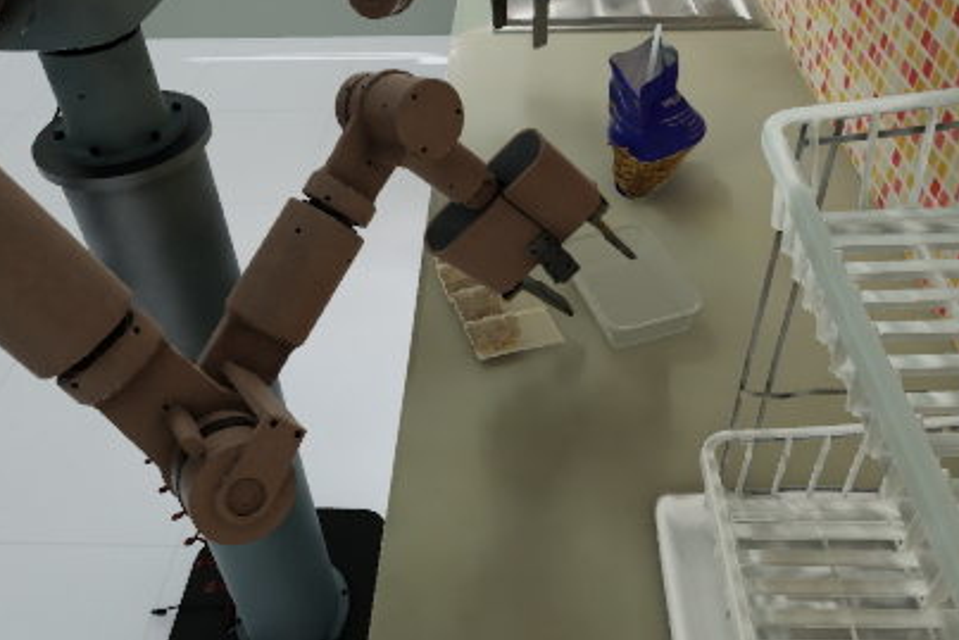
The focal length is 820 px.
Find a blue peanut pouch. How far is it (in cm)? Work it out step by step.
Pixel: (653, 115)
Edges: (620, 52), (668, 176)
Size in pixels = sqrt((668 - 620)**2 + (176 - 52)**2) = 133 px
Actual size ~ 17.4 cm
Depth = focal length * actual size / size in pixels = 820 * 17.4 / 133 = 107.3 cm
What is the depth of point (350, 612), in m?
1.557
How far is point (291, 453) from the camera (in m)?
0.508
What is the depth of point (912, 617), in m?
0.611
